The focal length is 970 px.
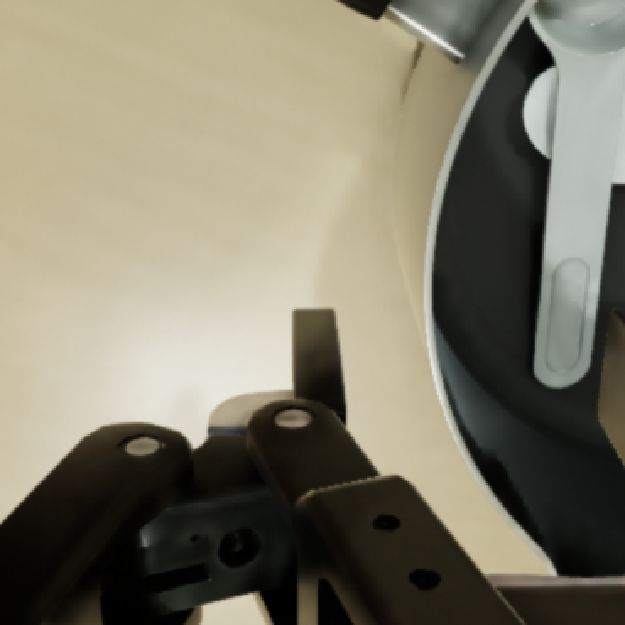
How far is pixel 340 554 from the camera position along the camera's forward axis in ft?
0.30

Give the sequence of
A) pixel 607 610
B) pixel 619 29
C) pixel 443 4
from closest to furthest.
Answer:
pixel 607 610
pixel 443 4
pixel 619 29

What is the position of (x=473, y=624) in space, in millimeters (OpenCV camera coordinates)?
(13, 26, 80)

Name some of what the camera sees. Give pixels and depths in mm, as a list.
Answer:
- measuring spoon (576, 7): 273 mm

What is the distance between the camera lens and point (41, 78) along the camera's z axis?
11.22 inches

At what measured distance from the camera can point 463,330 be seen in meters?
0.31

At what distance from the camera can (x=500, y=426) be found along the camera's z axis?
295 mm

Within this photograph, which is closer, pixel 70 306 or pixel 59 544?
pixel 59 544

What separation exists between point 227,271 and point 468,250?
0.08m

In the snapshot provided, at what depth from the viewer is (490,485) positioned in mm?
237

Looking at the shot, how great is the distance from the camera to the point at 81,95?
287 mm

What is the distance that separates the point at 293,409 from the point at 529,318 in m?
0.20

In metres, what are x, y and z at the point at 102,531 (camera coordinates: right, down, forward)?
(-0.022, 0.023, 0.101)

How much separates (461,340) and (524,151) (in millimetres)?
62

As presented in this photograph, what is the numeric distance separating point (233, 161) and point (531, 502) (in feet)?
0.43

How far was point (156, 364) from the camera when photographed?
1.053ft

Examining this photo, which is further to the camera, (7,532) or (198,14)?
(198,14)

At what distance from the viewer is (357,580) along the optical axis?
8.7 centimetres
